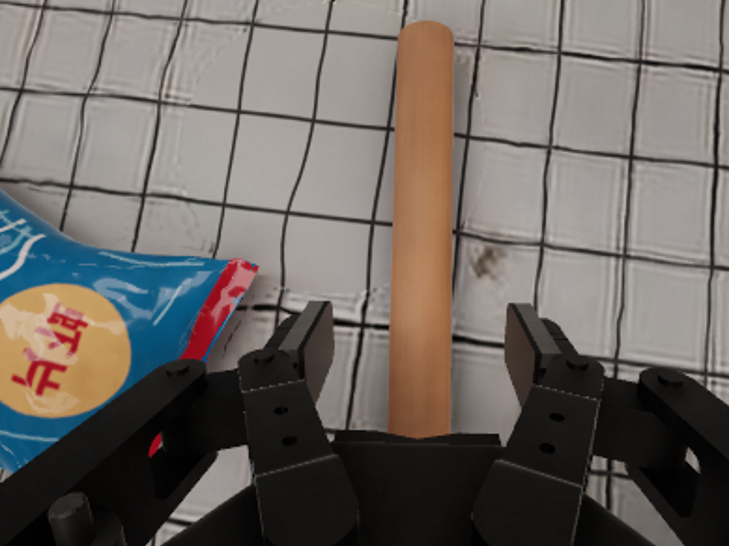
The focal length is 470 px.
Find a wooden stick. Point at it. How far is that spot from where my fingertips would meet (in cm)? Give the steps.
Where the fingertips would meet: at (418, 332), depth ~ 15.4 cm
Wooden stick: at (412, 354), depth ~ 18.5 cm
Ahead = object depth - fingertip depth = 18.5 - 15.4 = 3.1 cm
Right of the fingertips ~ -0.1 cm
Down from the fingertips ~ 1.4 cm
Straight-line distance = sqrt(ahead**2 + right**2 + down**2) = sqrt(3.1**2 + (-0.1)**2 + 1.4**2) = 3.4 cm
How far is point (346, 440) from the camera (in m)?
0.09
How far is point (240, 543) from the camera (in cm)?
6.5
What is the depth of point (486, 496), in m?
0.06
